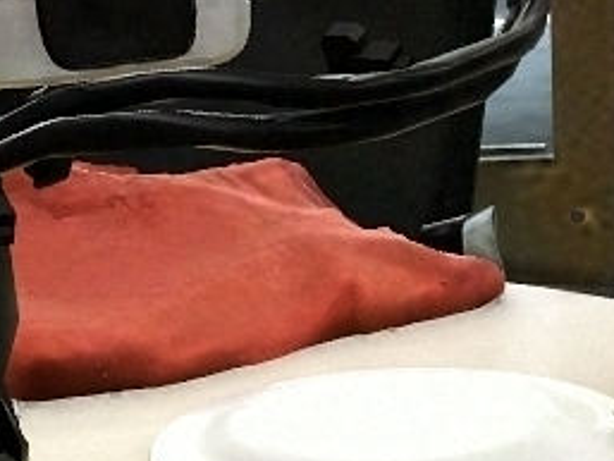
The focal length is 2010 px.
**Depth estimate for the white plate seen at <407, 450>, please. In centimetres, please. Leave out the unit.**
73.5

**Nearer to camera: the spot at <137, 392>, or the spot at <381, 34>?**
spot at <137, 392>

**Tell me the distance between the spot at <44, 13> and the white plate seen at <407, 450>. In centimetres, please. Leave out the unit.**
38.3

